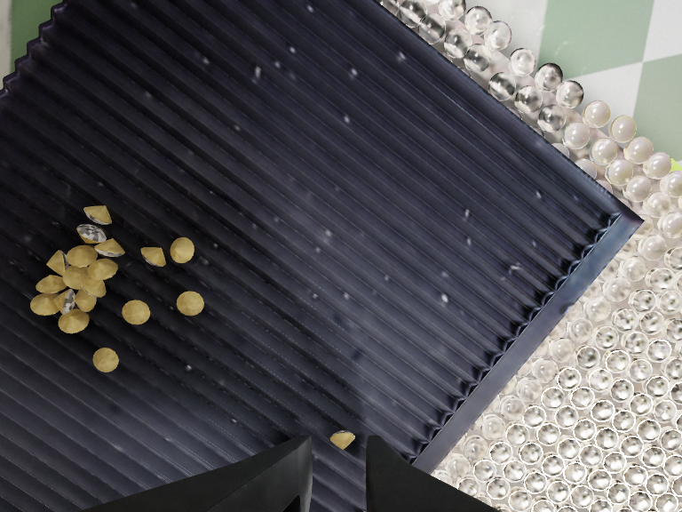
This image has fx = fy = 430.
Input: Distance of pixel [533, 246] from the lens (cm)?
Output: 10.0 cm
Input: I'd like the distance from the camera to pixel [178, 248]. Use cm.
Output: 10.6 cm
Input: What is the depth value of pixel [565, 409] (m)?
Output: 0.110 m
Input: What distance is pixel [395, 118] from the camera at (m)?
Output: 0.101 m
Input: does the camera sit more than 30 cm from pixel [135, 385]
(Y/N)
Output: N
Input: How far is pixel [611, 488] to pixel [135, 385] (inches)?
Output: 5.2 in
